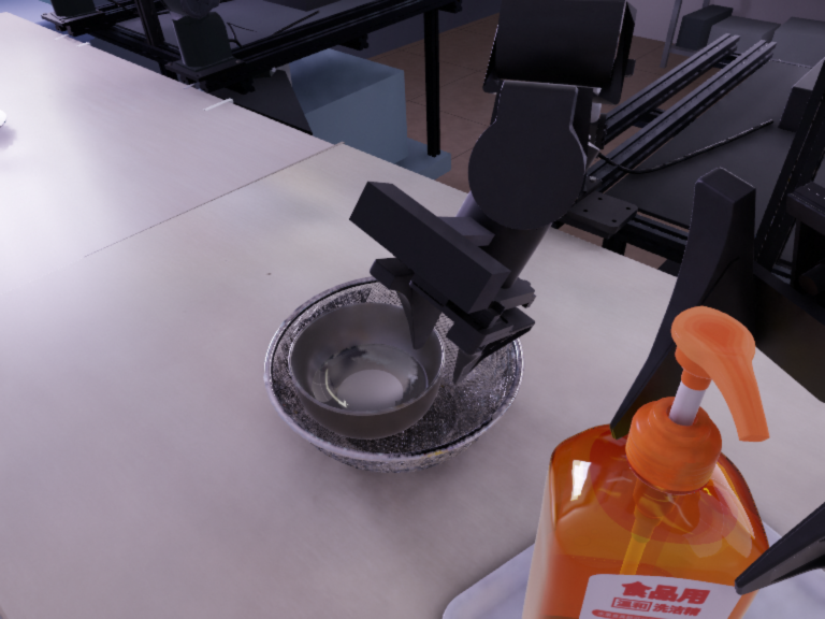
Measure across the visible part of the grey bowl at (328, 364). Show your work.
Real span ≈ 13.2 cm
Edges: (289, 370), (442, 370)
Span in pixels = 442 − 289 = 153 px
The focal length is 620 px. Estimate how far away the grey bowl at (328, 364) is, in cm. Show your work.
Depth = focal length × real span / span in pixels = 620 × 13.2 / 153 = 53.5 cm
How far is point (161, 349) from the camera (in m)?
0.646
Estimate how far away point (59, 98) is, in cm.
123.4
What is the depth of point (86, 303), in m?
0.708
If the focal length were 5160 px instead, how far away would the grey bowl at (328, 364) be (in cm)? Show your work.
Depth = focal length × real span / span in pixels = 5160 × 13.2 / 153 = 445.2 cm
